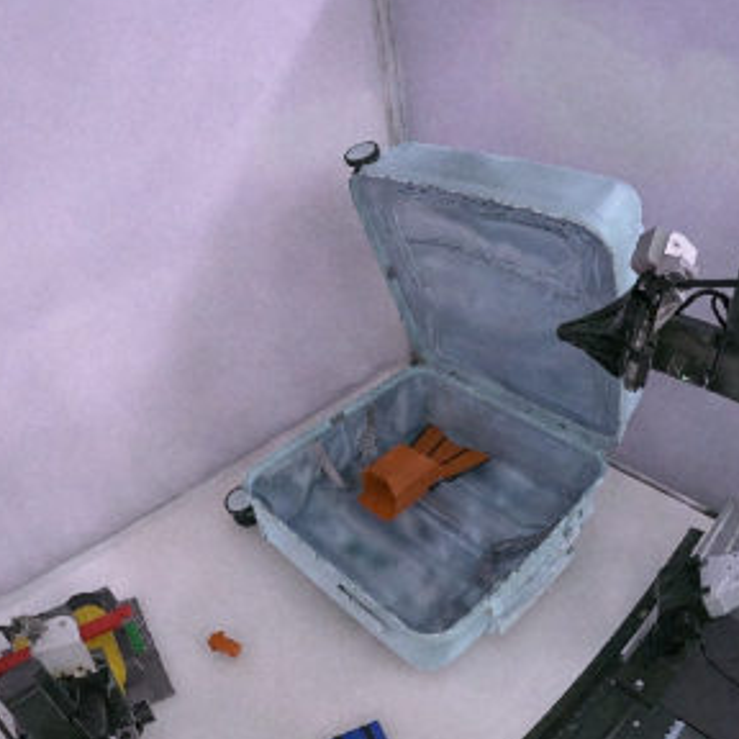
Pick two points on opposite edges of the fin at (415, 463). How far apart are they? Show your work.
Real span ~ 9.4 cm
Edges: (403, 443), (432, 492)
Apparent span = sqrt((432 - 403)**2 + (492 - 443)**2) = 57 px
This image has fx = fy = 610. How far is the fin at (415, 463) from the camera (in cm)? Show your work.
Distance = focal length * real span / apparent span = 610 * 9.4 / 57 = 100.6 cm
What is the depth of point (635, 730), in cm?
56.8
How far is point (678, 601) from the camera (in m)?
0.571
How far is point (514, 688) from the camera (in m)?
0.669
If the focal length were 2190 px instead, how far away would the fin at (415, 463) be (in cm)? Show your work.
Distance = focal length * real span / apparent span = 2190 * 9.4 / 57 = 361.2 cm
